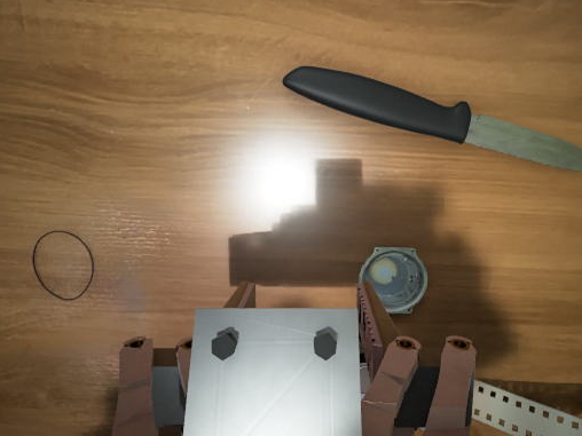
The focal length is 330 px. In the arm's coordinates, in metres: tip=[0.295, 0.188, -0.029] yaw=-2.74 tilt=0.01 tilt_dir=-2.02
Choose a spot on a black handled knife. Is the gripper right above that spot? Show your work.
Black handled knife: pixel (337, 94)
Going straight down, the gripper lands at: (308, 272)
Error right in the image ~ 0.017 m
Error up in the image ~ 0.111 m
Image right, in the arm's axes = (cos(yaw), sin(yaw)) = (cos(-2.74), sin(-2.74)) = (-0.920, -0.391)
Image up, in the arm's axes = (-sin(yaw), cos(yaw)) = (0.391, -0.920)
Move = error right * image right + error up * image up = 0.017 * (-0.920, -0.391) + 0.111 * (0.391, -0.920) = (0.028, -0.109) m
New position = tip + move = (0.295, 0.188) + (0.028, -0.109) = (0.323, 0.079) m
Distance to move = sqrt(0.028**2 + (-0.109)**2) = 0.113 m
Lined up (within 0.02 m)? 0.113 >= 0.02, so no
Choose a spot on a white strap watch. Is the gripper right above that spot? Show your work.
White strap watch: pixel (506, 409)
Going straight down, the gripper lands at: (308, 272)
Error right in the image ~ 0.129 m
Error up in the image ~ -0.086 m
Image right, in the arm's axes = (cos(yaw), sin(yaw)) = (cos(-2.74), sin(-2.74)) = (-0.920, -0.391)
Image up, in the arm's axes = (-sin(yaw), cos(yaw)) = (0.391, -0.920)
Move = error right * image right + error up * image up = 0.129 * (-0.920, -0.391) + (-0.086) * (0.391, -0.920) = (-0.152, 0.029) m
New position = tip + move = (0.295, 0.188) + (-0.152, 0.029) = (0.143, 0.217) m
Distance to move = sqrt((-0.152)**2 + 0.029**2) = 0.155 m
Lined up (within 0.02 m)? 0.155 >= 0.02, so no
